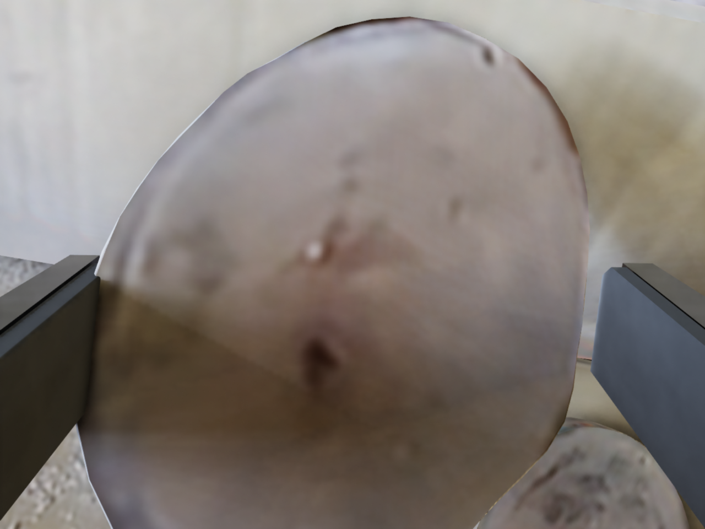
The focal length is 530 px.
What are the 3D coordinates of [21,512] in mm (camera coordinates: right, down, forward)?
(-93, 70, 150)

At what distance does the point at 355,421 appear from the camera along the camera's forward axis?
0.233 ft

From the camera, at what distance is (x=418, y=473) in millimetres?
71

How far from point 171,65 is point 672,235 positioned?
0.13 meters

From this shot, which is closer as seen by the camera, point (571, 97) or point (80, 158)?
point (571, 97)

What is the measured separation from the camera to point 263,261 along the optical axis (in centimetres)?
7.2

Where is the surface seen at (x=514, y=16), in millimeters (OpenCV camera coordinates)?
(33, -50, 107)

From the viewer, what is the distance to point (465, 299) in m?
0.08

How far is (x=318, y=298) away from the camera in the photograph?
73 mm

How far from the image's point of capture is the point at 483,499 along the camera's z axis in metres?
0.07

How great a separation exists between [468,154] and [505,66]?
0.057ft

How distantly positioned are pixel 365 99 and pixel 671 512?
136mm

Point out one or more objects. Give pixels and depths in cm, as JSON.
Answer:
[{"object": "large wooden disc", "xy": [356, 363], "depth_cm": 7.2}]

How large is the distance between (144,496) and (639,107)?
11.9 cm

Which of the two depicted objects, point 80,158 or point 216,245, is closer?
point 216,245

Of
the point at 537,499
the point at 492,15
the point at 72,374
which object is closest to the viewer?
the point at 72,374

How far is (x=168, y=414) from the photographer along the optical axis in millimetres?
66

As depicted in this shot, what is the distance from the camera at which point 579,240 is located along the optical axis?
0.273ft
